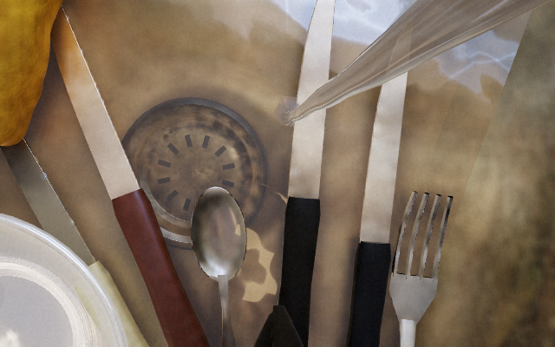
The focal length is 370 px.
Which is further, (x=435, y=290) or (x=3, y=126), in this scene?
(x=435, y=290)

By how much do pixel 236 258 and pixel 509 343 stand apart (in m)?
0.13

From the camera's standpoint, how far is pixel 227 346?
17.2 cm

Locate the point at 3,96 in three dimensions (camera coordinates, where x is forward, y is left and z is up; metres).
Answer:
(0.141, 0.104, 0.029)

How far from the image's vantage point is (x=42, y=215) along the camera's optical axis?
0.17 m

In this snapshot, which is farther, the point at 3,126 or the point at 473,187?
the point at 473,187

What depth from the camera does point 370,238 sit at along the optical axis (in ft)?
0.55

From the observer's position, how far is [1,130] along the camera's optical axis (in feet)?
0.47

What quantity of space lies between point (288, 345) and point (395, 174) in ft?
0.35

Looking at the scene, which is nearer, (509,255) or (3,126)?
(3,126)

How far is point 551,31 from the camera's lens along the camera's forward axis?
0.16 metres

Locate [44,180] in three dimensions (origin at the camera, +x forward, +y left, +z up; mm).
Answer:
(166, 104, -3)

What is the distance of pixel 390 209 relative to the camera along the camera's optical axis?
168 millimetres

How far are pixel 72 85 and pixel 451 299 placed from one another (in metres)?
0.20

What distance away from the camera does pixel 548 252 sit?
6.19 inches

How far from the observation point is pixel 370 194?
0.17 m
